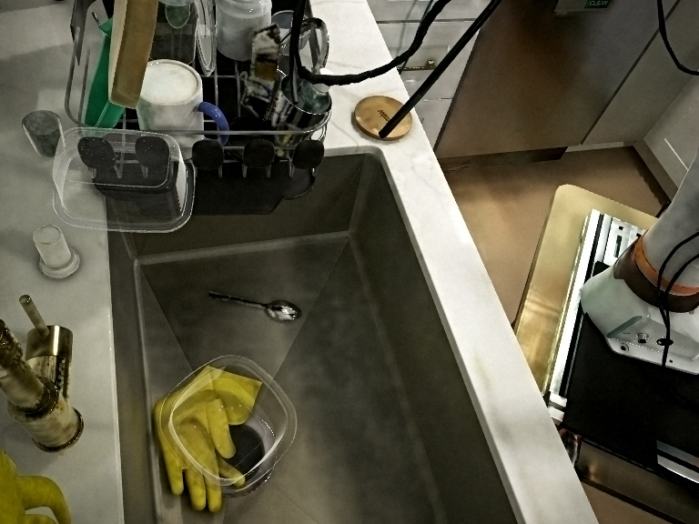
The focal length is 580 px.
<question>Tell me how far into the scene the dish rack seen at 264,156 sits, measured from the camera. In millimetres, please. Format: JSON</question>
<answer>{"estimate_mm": 704}</answer>
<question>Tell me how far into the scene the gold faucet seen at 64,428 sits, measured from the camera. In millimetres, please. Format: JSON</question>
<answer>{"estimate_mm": 568}</answer>
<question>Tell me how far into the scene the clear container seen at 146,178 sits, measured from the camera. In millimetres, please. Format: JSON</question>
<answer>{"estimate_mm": 633}</answer>
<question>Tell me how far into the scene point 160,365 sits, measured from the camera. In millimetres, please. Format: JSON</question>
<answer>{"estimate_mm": 899}</answer>
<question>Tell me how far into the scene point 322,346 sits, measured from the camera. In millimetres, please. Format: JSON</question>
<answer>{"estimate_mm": 963}</answer>
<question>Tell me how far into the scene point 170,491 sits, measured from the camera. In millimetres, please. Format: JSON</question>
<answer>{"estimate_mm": 804}</answer>
